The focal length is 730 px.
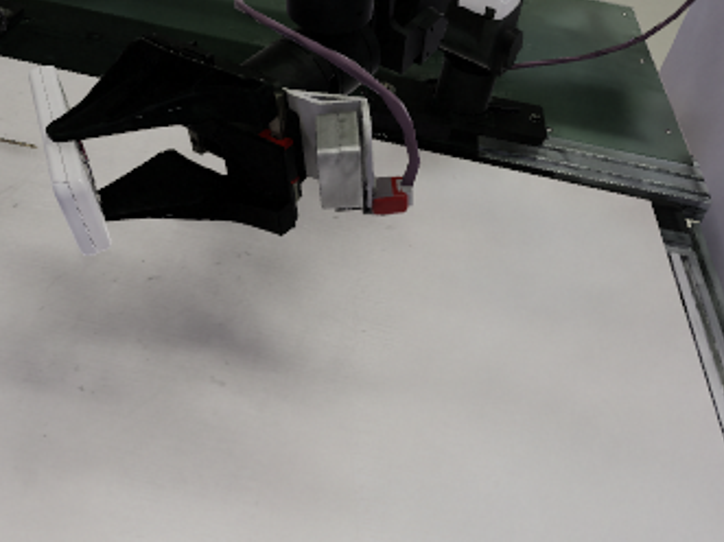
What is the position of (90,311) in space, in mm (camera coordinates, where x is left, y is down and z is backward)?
(205, 28, -568)

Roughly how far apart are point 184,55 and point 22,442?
0.27 m

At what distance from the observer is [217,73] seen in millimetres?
393

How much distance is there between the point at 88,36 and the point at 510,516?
0.69 m

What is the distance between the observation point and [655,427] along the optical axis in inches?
22.99

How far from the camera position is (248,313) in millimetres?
593

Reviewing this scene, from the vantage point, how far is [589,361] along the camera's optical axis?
62.0cm

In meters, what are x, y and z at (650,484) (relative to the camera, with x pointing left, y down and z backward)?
(-0.210, 0.151, -0.548)

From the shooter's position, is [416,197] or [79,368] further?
[416,197]

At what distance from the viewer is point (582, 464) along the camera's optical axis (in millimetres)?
549

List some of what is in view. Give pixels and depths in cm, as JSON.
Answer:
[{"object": "white remote control", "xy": [68, 165], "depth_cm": 38.4}]

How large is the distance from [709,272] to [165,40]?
625 mm

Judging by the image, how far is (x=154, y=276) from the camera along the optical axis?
603 mm

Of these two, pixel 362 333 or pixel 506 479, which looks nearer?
pixel 506 479

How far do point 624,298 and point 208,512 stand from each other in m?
0.41

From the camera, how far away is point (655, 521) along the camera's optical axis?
52.7 centimetres

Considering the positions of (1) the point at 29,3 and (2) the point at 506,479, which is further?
(1) the point at 29,3

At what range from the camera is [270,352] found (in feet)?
1.87
